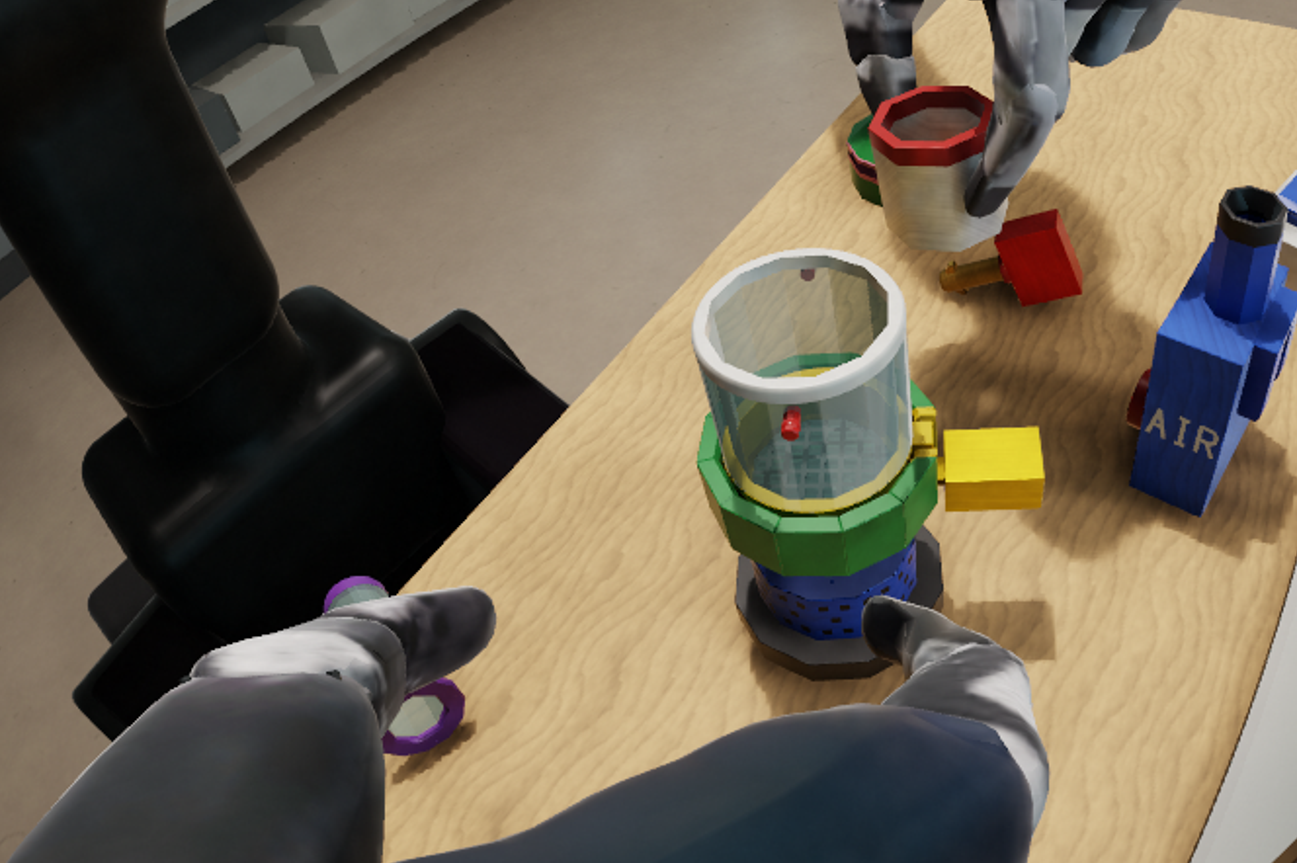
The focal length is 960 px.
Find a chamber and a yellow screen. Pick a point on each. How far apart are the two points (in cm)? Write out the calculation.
Chamber: at (794, 369), depth ≈ 25.8 cm
Yellow screen: at (967, 473), depth ≈ 23.5 cm
Difference across the image ≈ 5.0 cm
Depth difference = 25.8 - 23.5 = 2.3 cm
Distance = √(difference across the image² + depth difference²) = √(5.0² + 2.3²) = 5.5 cm
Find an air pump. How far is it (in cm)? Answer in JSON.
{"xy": [1245, 291], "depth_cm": 23.4}
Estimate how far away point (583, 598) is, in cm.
31.2
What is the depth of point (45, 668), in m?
1.284
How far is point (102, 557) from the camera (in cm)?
146.1
